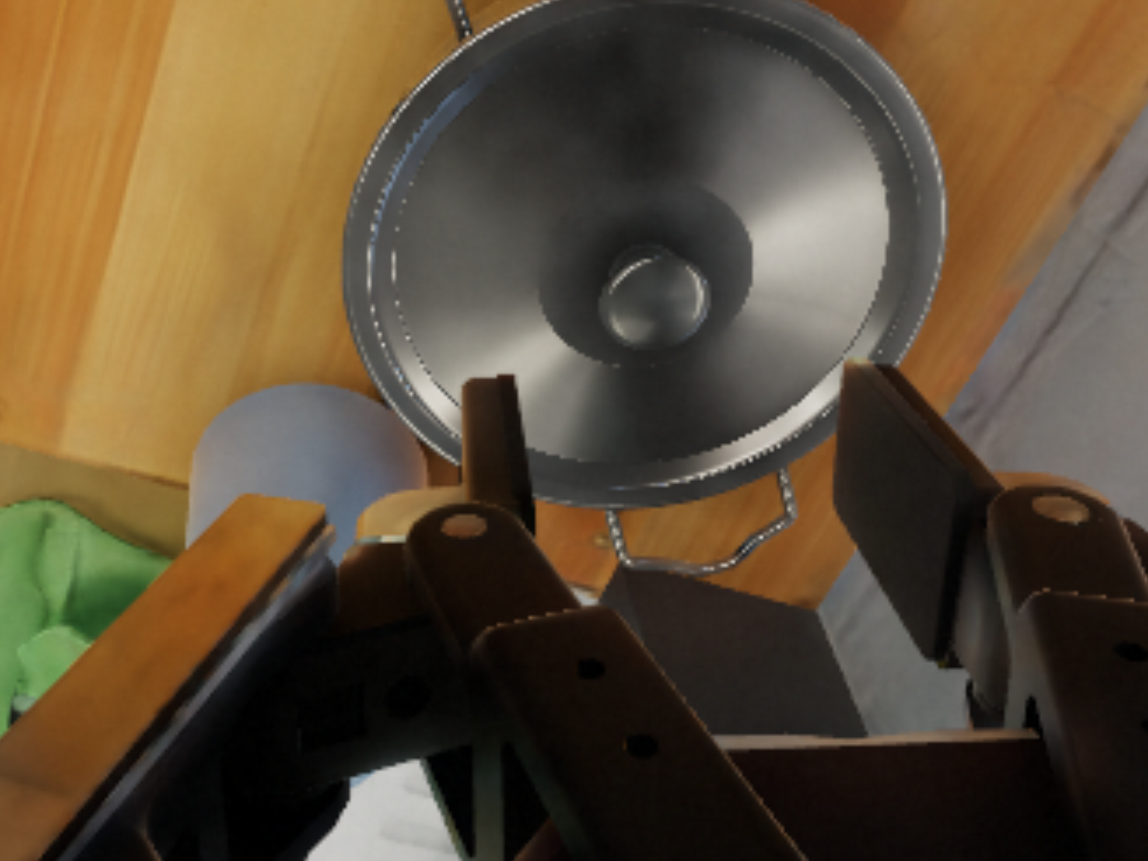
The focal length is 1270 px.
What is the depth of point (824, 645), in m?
0.277
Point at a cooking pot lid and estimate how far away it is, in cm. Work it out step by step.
Location: (572, 141)
Endpoints: (434, 449), (853, 29)
Size in the image = sqrt((853 - 434)^2 + (449 - 29)^2) = 593 px
True size: about 9.8 cm
Distance from the camera = focal length * true size / size in the image = 1270 * 9.8 / 593 = 21.0 cm
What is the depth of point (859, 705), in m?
0.262
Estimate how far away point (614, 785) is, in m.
0.082
